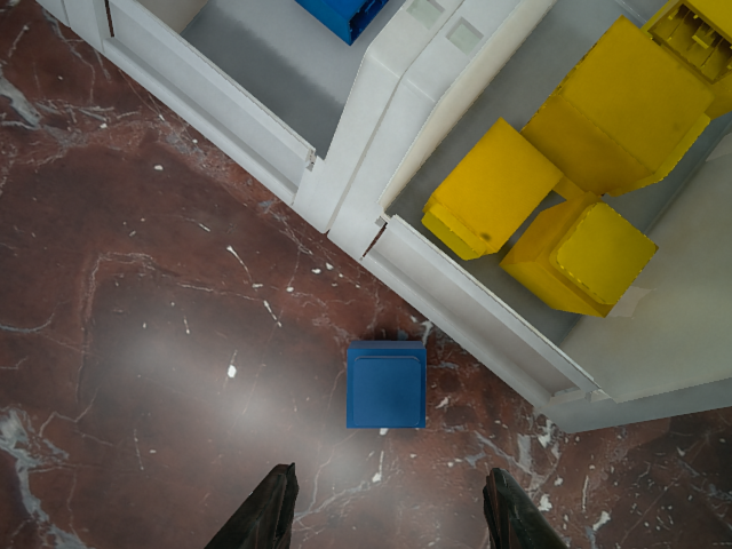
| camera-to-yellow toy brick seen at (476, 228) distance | 12.5 centimeters |
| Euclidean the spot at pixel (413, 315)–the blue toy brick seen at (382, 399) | 4.2 centimeters |
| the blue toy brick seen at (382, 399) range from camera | 13.7 centimeters |
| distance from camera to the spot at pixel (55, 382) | 16.9 centimeters |
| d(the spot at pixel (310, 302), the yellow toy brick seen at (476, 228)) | 8.1 centimeters |
